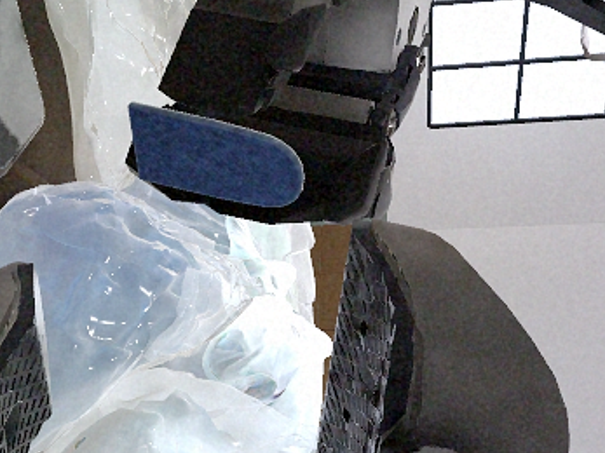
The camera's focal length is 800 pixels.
**how far away is the black phone near x=0, y=115 from the camera in this shot
Roughly is fine.**
41 cm

**From this vantage point, how far off is the spot at x=349, y=445? Roughly is fine.**
12 cm

**For this image, determine the depth of the spot at x=2, y=122. Roughly is fine.**
41 cm

**Let me know the depth of the spot at x=604, y=32. Roughly is fine.**
25 cm

**How distant is the black phone near x=0, y=115 from the spot at x=604, y=32? Roughly is fine.**
29 cm

**Would you say the spot at x=14, y=337 is behind the spot at x=2, y=35, depth-wise, from the camera's view? Return a boolean.**
False

**Between the spot at x=2, y=122 and the spot at x=349, y=445, how far is it? Roughly is fine.**
35 cm

